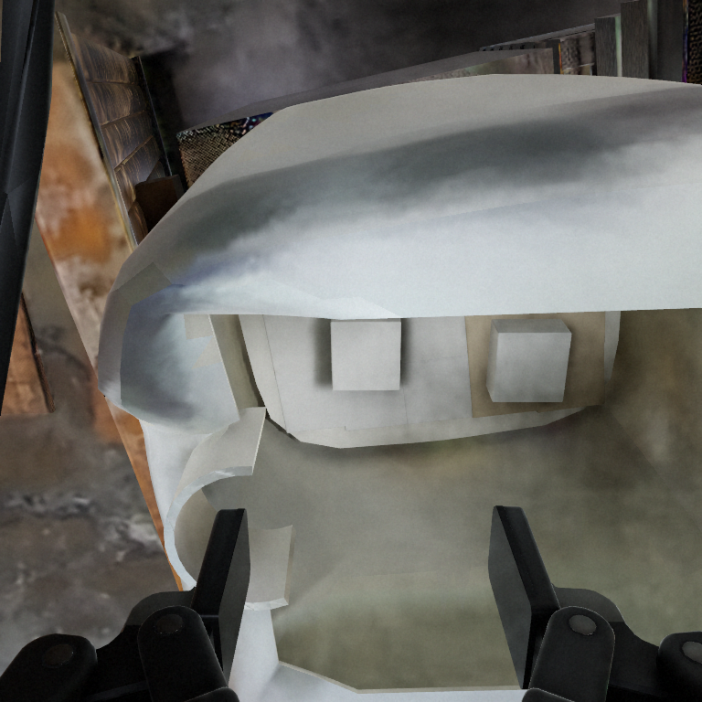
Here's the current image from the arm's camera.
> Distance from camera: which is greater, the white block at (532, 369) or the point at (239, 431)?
the white block at (532, 369)
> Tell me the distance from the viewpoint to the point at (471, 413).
47.4 centimetres
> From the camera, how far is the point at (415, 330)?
44.9 centimetres
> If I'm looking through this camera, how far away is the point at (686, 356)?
38.7 centimetres
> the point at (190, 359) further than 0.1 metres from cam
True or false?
true
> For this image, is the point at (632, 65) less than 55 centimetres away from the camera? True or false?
true
